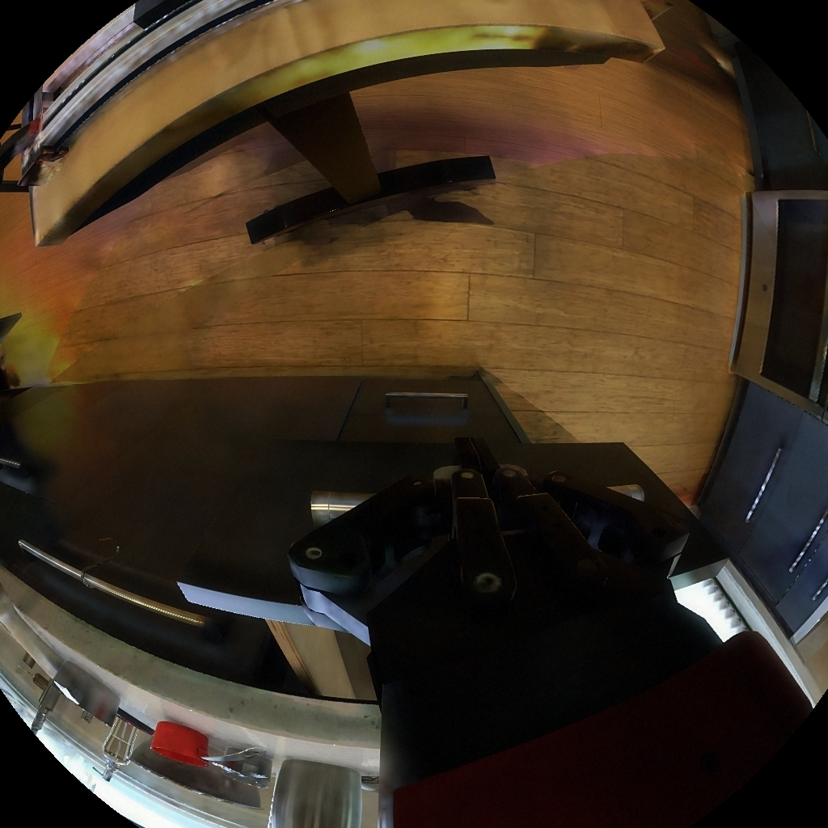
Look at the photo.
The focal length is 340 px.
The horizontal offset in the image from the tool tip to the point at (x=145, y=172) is 27 centimeters to the left.
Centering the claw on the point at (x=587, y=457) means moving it 11 centimeters to the right and 4 centimeters down.
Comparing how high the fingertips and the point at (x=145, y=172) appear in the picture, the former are lower.
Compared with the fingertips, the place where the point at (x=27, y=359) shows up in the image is higher.
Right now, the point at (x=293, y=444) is 15 centimeters from the gripper tips.
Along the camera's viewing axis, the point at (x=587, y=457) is 25 centimeters out.
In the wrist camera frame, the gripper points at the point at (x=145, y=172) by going up.
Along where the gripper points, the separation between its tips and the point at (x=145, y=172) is 10 centimeters.
